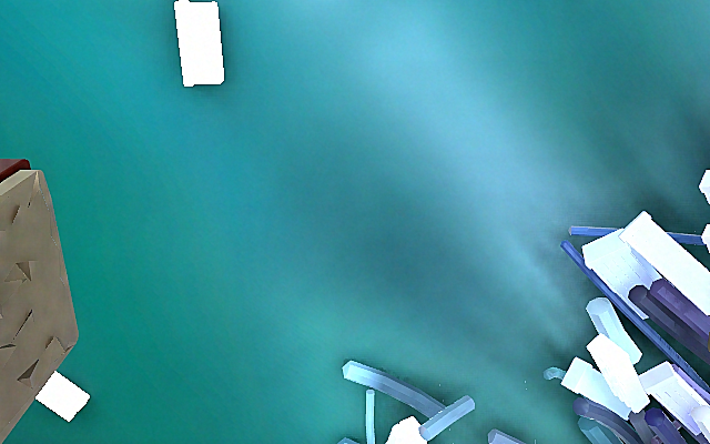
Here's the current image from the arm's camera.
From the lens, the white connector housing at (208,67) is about 0.160 m away.
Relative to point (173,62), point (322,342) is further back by 0.035 m.
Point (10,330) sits 0.063 m from the camera.
